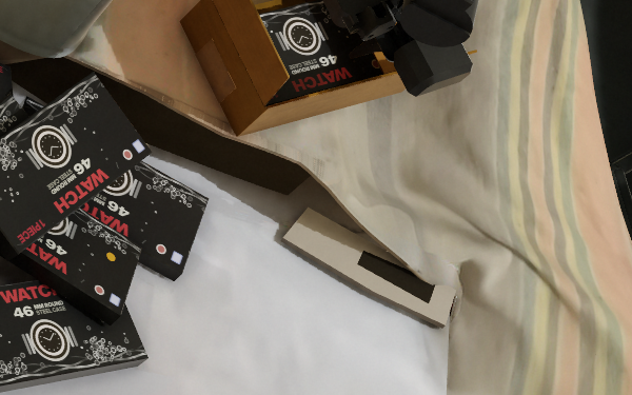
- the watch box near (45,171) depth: 2.27 m
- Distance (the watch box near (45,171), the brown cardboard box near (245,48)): 0.21 m
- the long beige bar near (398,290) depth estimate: 2.47 m
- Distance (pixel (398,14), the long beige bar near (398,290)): 0.29 m
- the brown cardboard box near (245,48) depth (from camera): 2.35 m
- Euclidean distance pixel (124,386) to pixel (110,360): 0.04 m
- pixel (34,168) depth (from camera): 2.27 m
